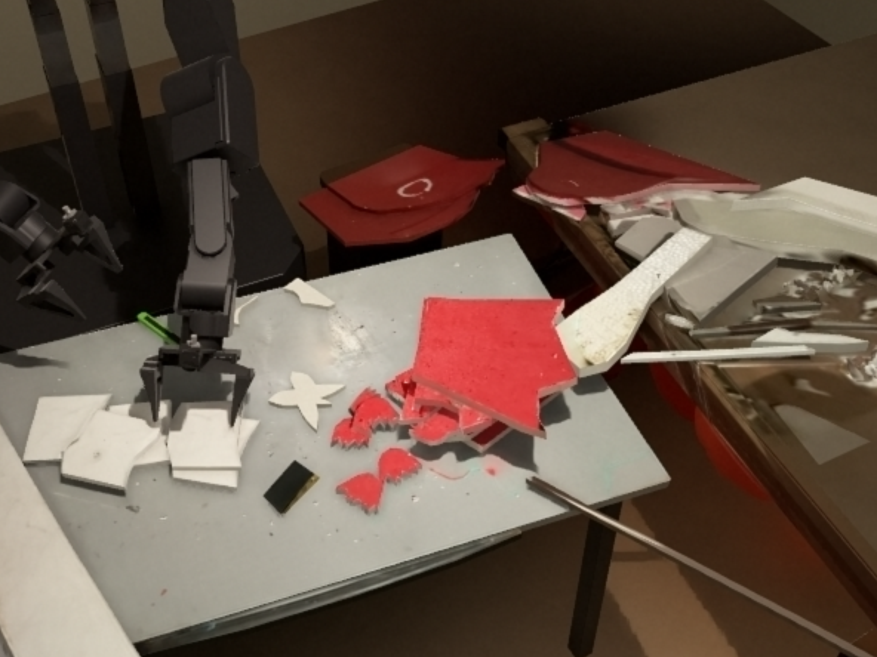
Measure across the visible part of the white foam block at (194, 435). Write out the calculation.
True size ≈ 9.5 cm
Opposite edges: (169, 435), (239, 435)
Size in the image = 239 - 169 = 70 px
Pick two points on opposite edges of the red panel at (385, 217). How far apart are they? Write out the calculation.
True size ≈ 27.1 cm
Opposite edges: (312, 217), (460, 218)
Size in the image = √((460 - 312)² + (218 - 217)²) = 148 px
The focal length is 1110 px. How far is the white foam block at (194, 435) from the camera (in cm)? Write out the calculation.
Distance = focal length · true size / size in the image = 1110 · 9.5 / 70 = 150.6 cm
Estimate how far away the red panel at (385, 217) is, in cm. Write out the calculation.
Distance = focal length · true size / size in the image = 1110 · 27.1 / 148 = 203.2 cm
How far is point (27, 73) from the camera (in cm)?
290.5
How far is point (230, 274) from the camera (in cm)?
152.6
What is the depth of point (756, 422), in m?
1.467
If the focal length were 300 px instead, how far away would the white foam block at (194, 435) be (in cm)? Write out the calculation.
Distance = focal length · true size / size in the image = 300 · 9.5 / 70 = 40.7 cm
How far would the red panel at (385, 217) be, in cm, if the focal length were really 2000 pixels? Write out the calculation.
Distance = focal length · true size / size in the image = 2000 · 27.1 / 148 = 366.2 cm
